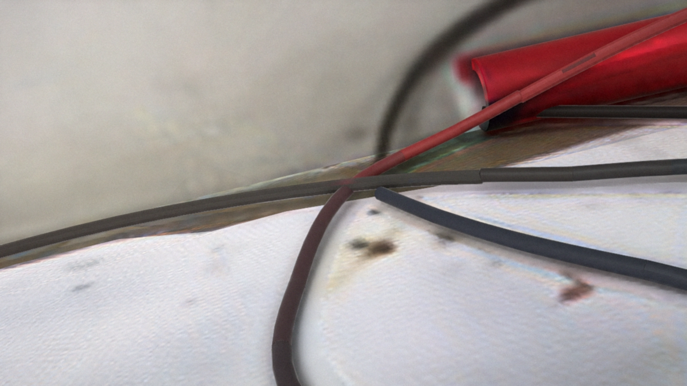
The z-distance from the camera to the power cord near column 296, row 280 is 205 mm.
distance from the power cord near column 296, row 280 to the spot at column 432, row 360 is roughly 61 mm
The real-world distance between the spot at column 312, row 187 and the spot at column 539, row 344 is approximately 131 mm.
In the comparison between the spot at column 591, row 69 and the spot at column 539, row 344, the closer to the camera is the spot at column 539, row 344.
